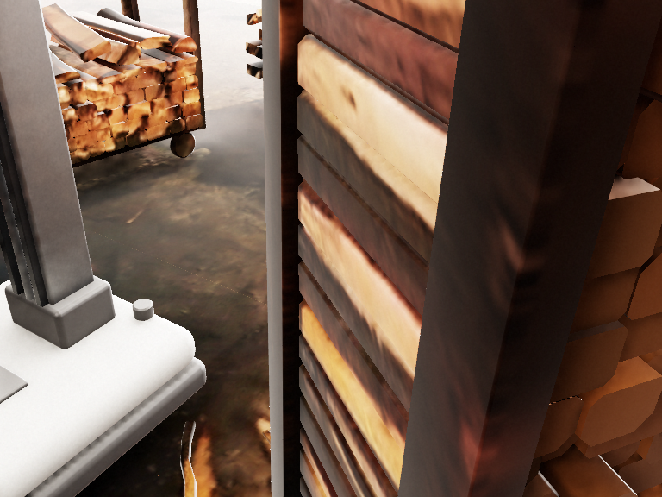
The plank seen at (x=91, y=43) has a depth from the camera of 2.016 metres.
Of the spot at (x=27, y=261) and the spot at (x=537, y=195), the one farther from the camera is the spot at (x=27, y=261).
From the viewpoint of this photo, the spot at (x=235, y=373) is 1.507 metres away.
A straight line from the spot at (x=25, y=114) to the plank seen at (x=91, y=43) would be 1.067 metres long.
